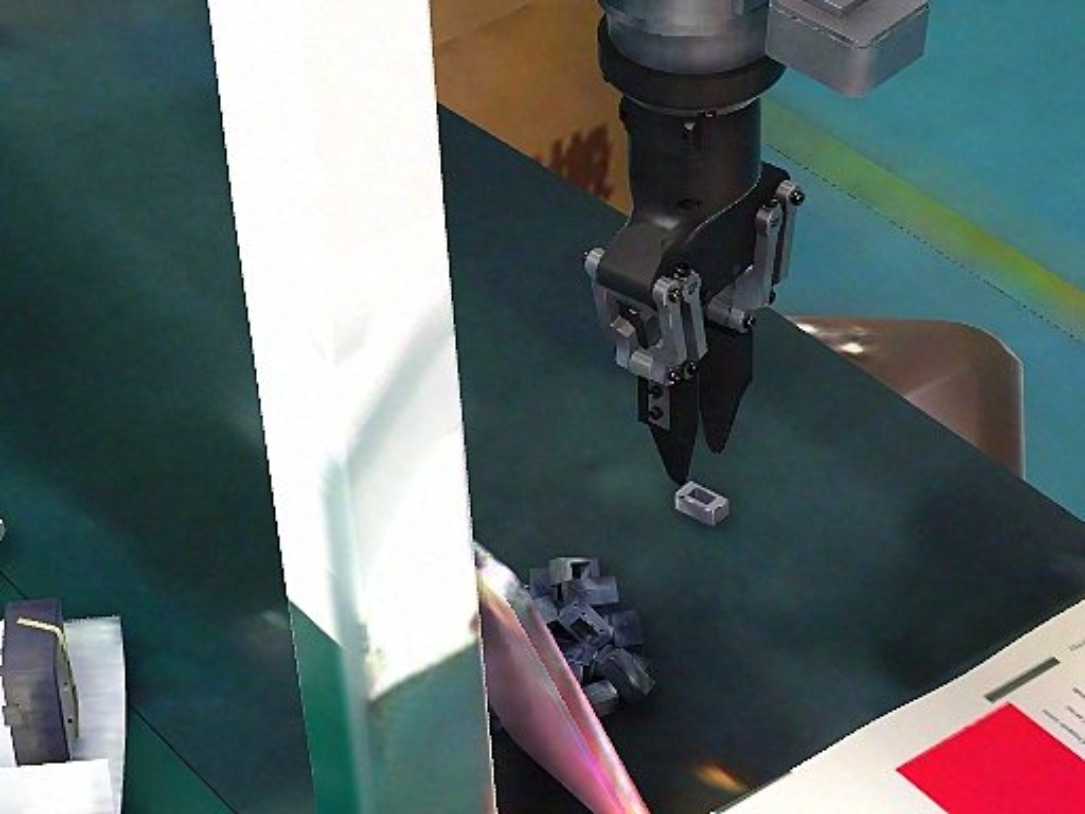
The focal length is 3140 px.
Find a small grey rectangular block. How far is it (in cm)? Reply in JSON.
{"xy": [700, 505], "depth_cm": 124.8}
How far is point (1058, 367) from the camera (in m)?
2.553
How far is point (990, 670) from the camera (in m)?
1.176
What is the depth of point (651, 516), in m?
1.257
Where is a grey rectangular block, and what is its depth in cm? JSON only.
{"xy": [634, 689], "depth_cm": 116.4}
